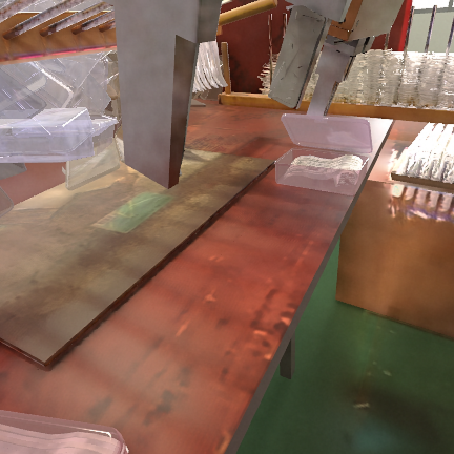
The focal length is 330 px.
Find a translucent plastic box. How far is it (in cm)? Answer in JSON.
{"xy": [345, 129], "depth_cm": 32.4}
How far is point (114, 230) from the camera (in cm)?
27.8
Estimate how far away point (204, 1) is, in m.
0.06
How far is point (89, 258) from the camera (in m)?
0.25
